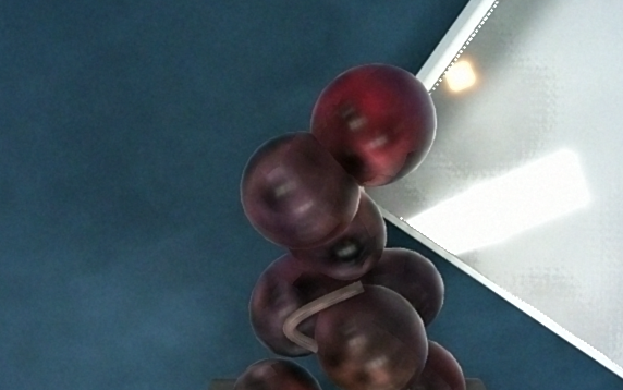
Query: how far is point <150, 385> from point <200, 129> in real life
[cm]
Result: 8
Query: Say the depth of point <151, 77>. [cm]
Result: 12
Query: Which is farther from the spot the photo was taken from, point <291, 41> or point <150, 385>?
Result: point <150, 385>
